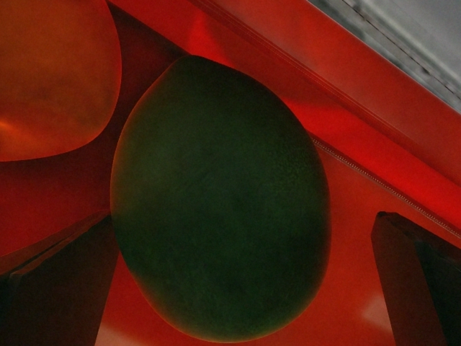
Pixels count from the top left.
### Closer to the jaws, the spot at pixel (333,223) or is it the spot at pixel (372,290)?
spot at pixel (333,223)

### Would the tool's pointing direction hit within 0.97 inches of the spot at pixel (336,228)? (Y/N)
N

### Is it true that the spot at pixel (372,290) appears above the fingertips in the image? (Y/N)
N

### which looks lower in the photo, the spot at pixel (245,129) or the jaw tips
the jaw tips

